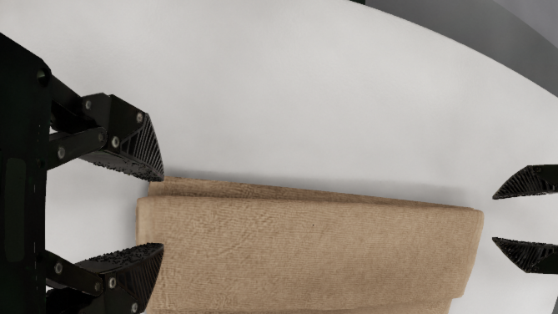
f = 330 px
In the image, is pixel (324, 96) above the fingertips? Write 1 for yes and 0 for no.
1.

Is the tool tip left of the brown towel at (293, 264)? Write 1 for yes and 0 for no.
1

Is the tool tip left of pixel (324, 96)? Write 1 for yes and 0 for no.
1

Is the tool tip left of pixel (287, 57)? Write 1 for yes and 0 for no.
1

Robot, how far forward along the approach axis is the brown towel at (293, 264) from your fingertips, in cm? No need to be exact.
7 centimeters.

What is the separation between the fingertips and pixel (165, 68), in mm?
110 millimeters from the fingertips.

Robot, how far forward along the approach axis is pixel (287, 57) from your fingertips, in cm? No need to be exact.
5 centimeters.

